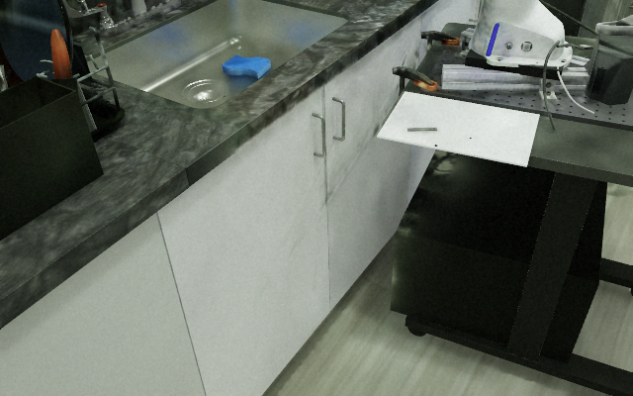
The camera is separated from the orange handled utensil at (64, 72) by 88.5 centimeters.
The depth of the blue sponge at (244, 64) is 148.7 centimeters.
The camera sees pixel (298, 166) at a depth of 123.2 centimeters.
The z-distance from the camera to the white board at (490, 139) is 115.0 centimeters.
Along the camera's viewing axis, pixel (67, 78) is 87.9 centimeters out.
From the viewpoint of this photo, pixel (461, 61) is 140.3 centimeters away.
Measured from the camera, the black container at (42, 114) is 78.2 centimeters away.
